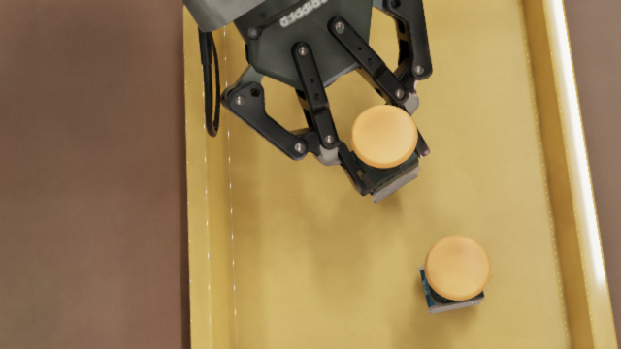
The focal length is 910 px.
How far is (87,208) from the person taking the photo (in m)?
0.645

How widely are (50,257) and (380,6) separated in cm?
28.8

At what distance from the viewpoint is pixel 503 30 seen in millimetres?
655

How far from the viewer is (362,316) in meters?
0.605

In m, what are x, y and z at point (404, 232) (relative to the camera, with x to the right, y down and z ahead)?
(0.064, 0.039, 0.619)

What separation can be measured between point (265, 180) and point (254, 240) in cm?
4.3

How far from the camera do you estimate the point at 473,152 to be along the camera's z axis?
63.1cm

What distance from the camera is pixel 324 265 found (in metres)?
0.617

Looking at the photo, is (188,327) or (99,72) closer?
(188,327)

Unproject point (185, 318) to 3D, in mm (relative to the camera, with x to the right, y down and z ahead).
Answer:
(-84, 98, 617)

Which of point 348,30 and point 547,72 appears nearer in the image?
point 348,30

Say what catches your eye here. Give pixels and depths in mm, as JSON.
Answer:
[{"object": "orange button", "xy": [379, 148], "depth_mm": 523}]

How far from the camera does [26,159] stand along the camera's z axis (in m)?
0.659

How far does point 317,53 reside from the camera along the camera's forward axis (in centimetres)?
54.1

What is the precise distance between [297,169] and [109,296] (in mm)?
156

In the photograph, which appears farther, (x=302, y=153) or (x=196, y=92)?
(x=196, y=92)

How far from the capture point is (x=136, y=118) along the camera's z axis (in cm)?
66.1

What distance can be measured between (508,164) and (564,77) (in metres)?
0.069
